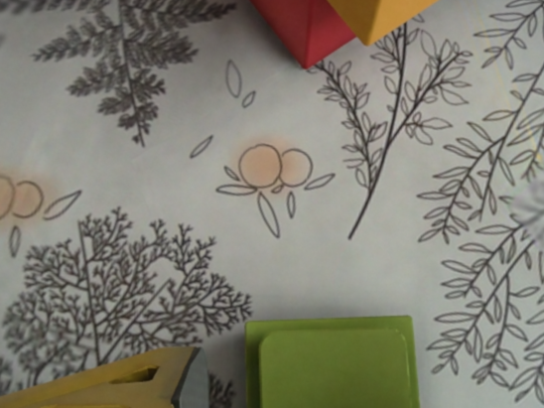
Report the depth value at pixel [297, 335]. Use millimeters.
Answer: That's 135 millimeters.
How far away does pixel [231, 65] sit from the point where this was shot? Use millimeters.
Answer: About 175 millimeters from the camera.
What's the camera depth reading for pixel [234, 291]? Use millimeters.
Answer: Roughly 161 millimeters.
Please tell me the depth of pixel [532, 168] as seen from the camera. Use millimeters.
Answer: 169 millimeters, roughly.
What's the camera depth reading for pixel [436, 214]? Use millimeters.
Answer: Around 166 millimeters.
Let me know the depth of pixel [481, 385]. Use millimeters.
Answer: 157 millimeters or so.
What's the spatial distance between pixel [436, 214] and pixel [297, 335]? Use millimeters.
Answer: It's about 49 millimeters.
